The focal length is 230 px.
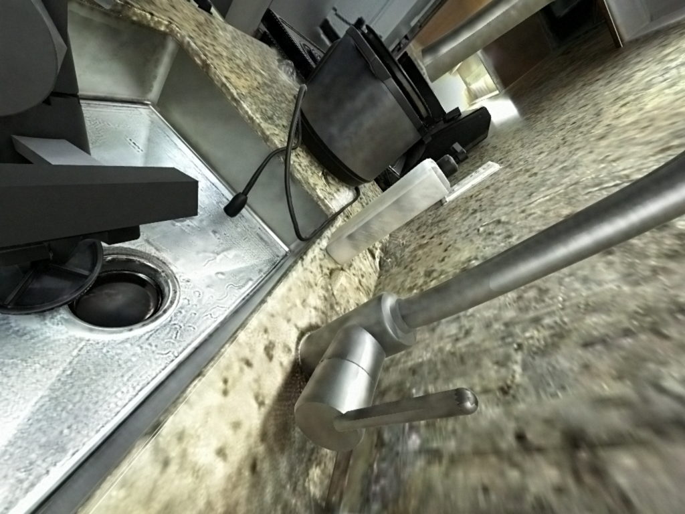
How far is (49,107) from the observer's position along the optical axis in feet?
0.427

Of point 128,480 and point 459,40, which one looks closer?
point 128,480

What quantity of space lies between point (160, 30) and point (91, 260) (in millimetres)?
365

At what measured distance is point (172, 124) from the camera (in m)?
0.441

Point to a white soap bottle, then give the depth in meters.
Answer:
(393, 209), 0.283 meters

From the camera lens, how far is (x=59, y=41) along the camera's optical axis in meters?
0.096

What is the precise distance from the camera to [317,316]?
26.1 centimetres

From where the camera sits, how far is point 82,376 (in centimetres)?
21.8

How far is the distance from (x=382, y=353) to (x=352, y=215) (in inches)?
13.70

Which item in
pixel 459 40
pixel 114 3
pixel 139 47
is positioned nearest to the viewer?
pixel 459 40

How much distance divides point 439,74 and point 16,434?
460 millimetres

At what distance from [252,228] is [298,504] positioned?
16.23 inches

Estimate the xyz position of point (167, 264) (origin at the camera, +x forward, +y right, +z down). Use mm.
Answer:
(325, -246, 10)

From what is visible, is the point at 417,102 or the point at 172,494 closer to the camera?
the point at 172,494

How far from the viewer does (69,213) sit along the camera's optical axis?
0.106 m

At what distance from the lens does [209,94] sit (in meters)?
0.399

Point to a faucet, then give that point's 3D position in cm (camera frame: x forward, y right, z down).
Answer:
(344, 385), at (13.4, 0.1, 7.4)

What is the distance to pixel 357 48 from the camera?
36.3cm

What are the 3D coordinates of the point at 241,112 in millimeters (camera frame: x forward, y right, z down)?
(395, -173, -247)

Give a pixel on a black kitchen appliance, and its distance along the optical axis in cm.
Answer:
(364,91), 38.0 cm
